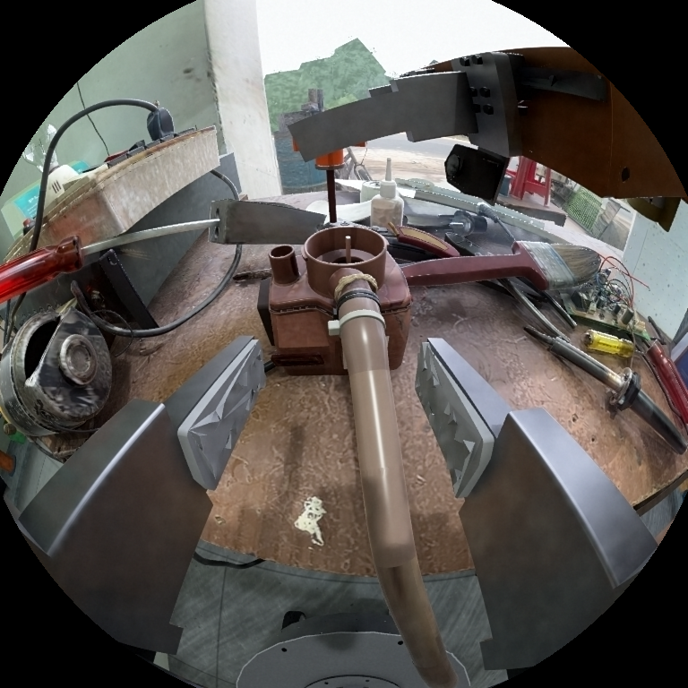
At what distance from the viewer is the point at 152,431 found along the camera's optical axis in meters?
0.026

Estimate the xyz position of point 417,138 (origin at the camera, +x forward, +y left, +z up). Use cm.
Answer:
(6.9, -2.6, 7.3)

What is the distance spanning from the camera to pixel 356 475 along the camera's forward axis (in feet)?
0.408

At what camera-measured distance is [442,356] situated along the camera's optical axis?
57 mm

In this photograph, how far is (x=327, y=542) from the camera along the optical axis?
101 millimetres

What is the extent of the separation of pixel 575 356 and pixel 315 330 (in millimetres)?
200

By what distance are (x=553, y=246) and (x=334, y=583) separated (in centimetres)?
99.4

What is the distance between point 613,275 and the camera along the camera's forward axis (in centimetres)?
25.5

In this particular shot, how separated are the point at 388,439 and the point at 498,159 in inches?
5.23

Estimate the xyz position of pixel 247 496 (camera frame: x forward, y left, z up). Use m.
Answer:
(0.116, 0.052, -0.083)

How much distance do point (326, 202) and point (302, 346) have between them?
304 millimetres

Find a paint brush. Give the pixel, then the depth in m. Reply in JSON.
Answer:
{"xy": [564, 270], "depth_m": 0.177}

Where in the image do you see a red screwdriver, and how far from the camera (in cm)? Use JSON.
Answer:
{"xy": [70, 247], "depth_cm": 9.5}

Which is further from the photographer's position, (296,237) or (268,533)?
(296,237)

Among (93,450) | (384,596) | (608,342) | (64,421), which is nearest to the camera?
(93,450)

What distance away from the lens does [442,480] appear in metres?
0.119

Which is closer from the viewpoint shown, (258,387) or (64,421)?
(258,387)

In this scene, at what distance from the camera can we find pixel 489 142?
0.061 meters

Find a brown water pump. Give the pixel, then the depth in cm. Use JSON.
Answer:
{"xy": [284, 313], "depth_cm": 13.6}

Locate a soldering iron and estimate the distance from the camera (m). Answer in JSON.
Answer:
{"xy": [627, 389], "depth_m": 0.109}

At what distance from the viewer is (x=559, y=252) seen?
18.9 cm
